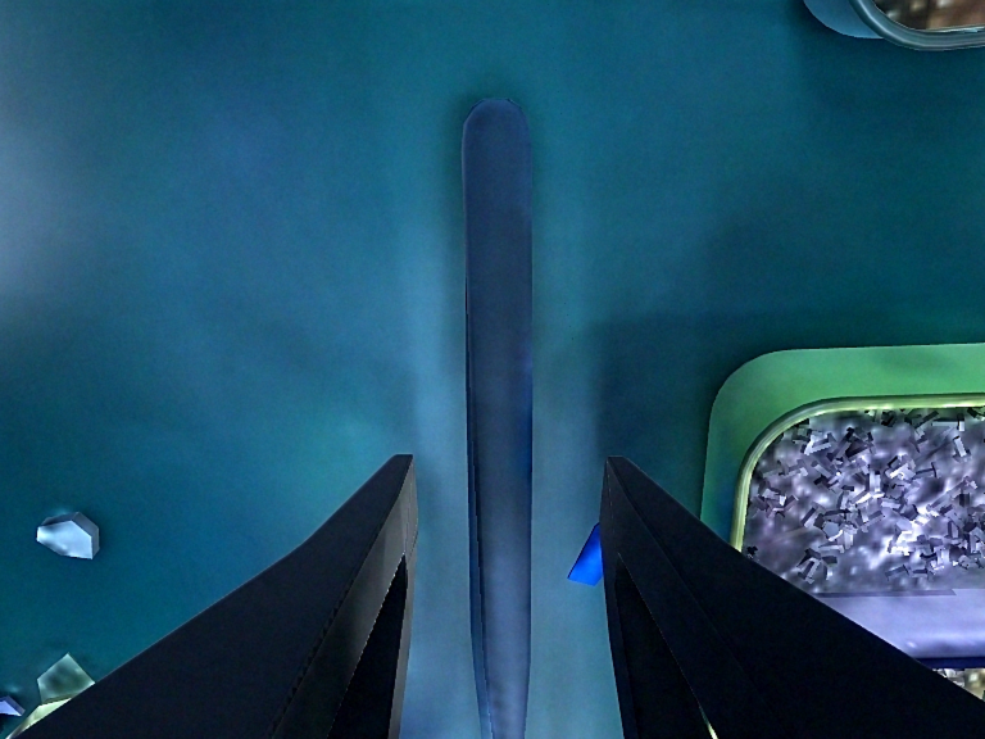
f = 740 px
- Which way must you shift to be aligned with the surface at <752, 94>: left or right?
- Right.
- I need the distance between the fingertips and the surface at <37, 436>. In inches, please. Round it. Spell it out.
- Three inches.
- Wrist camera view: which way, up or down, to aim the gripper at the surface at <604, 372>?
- Up.
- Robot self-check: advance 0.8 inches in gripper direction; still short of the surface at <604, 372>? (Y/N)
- N.
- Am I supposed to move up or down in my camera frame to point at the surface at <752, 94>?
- Up.
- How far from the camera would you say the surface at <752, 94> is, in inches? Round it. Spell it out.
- Four inches.
